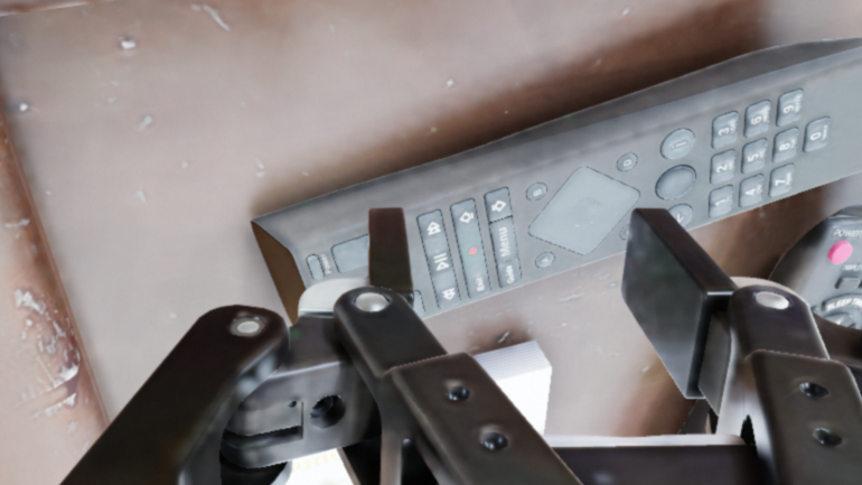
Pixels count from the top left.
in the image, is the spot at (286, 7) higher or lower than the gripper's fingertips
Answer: Higher
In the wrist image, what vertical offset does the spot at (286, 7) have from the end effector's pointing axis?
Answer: Up: 45 millimetres
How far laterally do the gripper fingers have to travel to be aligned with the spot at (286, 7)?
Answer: Left: 49 millimetres
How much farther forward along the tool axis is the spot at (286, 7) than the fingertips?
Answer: 35 millimetres
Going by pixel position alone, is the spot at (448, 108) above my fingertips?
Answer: Yes
